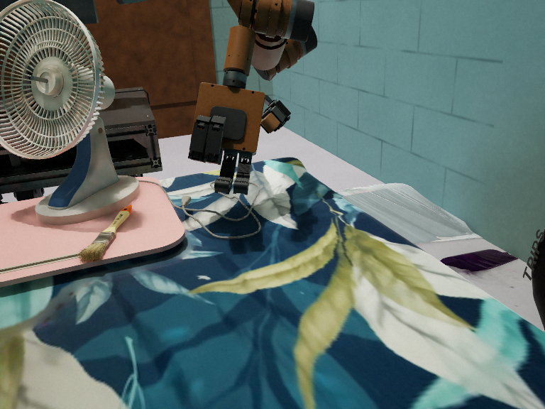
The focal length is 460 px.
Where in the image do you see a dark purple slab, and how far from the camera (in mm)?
(475, 261), 1195 mm

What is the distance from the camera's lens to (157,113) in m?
2.55

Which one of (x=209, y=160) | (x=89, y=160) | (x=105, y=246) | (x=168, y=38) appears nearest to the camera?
(x=105, y=246)

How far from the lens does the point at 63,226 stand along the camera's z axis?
34.64 inches

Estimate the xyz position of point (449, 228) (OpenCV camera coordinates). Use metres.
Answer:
(0.520, 0.070, 1.358)

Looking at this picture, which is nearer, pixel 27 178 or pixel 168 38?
pixel 27 178

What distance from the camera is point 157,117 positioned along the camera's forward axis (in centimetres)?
255.5

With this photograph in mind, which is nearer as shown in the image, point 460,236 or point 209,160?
point 209,160

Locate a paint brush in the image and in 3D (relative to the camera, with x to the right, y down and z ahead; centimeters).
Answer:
[93, 248], at (-29.3, 7.2, 75.6)

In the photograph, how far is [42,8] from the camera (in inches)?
32.93

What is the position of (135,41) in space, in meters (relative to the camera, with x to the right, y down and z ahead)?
(-0.704, -0.834, 2.372)

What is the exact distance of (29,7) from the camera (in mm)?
834

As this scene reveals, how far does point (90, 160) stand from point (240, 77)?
352mm

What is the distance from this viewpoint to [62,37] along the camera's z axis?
84.7 centimetres

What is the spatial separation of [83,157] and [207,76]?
5.703 feet

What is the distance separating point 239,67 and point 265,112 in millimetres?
140

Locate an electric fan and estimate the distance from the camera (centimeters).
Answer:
(94, 175), 95.6 centimeters

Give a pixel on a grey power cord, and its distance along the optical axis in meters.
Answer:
(185, 198), 0.958 meters

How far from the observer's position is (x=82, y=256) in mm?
752

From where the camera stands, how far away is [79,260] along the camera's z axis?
0.75m

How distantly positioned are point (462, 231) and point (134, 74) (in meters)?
1.83
